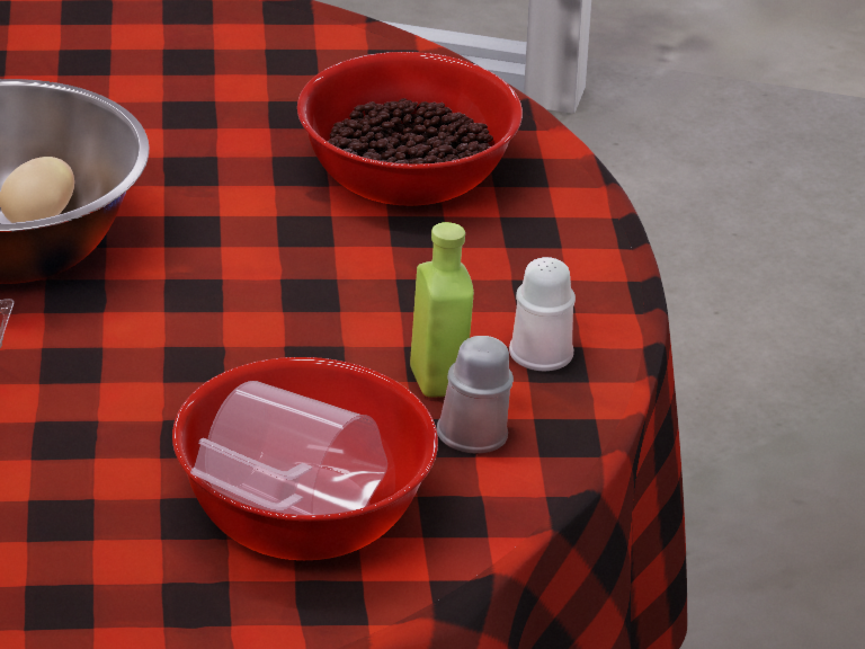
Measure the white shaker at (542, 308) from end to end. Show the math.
Real size ≈ 7.7 cm
Endpoints: (540, 370), (544, 258)
Apparent size = sqrt((544 - 540)^2 + (370 - 258)^2) = 112 px
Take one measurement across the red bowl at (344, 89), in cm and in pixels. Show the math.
Real size ≈ 15.3 cm
Endpoints: (305, 129), (517, 129)
Apparent size = 517 - 305 = 212 px
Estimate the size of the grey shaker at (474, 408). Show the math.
Real size ≈ 7.8 cm
Endpoints: (470, 452), (481, 335)
Apparent size = sqrt((481 - 470)^2 + (452 - 335)^2) = 118 px
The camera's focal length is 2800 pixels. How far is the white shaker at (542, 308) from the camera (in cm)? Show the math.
Distance = focal length * real size / apparent size = 2800 * 7.7 / 112 = 192.5 cm
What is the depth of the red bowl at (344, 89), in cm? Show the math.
Distance = focal length * real size / apparent size = 2800 * 15.3 / 212 = 202.1 cm
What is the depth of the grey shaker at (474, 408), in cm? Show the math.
Distance = focal length * real size / apparent size = 2800 * 7.8 / 118 = 185.1 cm
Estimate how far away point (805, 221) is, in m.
3.393
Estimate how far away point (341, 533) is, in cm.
166.0
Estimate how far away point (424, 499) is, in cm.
175.3
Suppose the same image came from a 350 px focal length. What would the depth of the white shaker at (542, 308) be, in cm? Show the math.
Distance = focal length * real size / apparent size = 350 * 7.7 / 112 = 24.1 cm
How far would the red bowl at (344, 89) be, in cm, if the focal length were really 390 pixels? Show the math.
Distance = focal length * real size / apparent size = 390 * 15.3 / 212 = 28.1 cm
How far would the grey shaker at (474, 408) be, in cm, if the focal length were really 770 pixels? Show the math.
Distance = focal length * real size / apparent size = 770 * 7.8 / 118 = 50.9 cm
